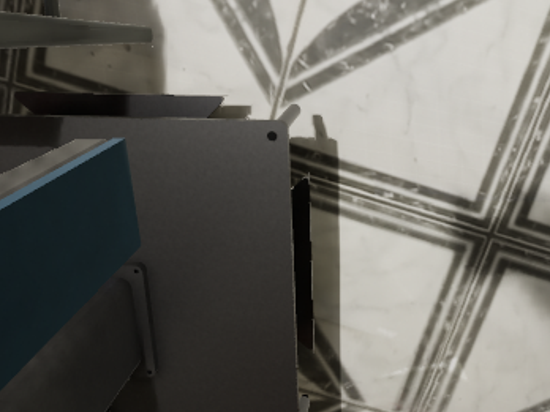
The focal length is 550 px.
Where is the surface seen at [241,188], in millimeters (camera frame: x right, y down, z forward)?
(-38, -24, 732)

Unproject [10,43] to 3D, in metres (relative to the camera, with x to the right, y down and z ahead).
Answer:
(-0.291, -0.188, 0.686)

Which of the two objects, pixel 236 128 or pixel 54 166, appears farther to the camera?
pixel 236 128

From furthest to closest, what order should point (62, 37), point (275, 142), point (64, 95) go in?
1. point (64, 95)
2. point (62, 37)
3. point (275, 142)

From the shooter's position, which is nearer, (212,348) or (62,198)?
(62,198)

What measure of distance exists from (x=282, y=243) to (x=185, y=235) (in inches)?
5.02

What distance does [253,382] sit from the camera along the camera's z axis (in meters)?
0.843

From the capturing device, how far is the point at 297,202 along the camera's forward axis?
2.920ft

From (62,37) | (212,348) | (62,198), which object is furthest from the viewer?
(212,348)

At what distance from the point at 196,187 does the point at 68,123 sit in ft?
0.566

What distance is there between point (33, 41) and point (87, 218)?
70.9cm

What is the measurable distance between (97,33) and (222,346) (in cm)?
47.7

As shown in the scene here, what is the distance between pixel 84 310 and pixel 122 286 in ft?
0.218

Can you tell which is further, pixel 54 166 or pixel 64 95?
pixel 64 95

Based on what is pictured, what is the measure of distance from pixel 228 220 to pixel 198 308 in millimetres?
143

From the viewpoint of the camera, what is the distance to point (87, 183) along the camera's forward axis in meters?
0.089

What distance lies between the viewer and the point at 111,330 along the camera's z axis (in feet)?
2.493

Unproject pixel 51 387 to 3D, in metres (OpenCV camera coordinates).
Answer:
(-0.220, 0.183, 0.646)

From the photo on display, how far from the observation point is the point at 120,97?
0.885m

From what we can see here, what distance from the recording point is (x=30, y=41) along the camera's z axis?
715 millimetres

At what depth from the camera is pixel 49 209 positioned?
0.264 feet

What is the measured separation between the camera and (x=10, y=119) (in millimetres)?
761

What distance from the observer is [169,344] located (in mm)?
845
